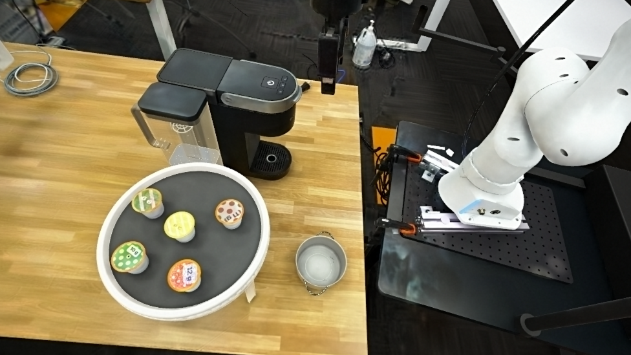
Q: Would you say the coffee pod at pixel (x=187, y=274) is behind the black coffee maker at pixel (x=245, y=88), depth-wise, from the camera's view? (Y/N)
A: N
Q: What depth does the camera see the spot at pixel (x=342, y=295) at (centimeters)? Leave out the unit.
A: 71.5
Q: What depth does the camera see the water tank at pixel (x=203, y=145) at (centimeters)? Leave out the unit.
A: 64.5
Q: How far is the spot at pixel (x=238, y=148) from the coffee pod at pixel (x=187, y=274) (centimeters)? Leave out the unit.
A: 36.3
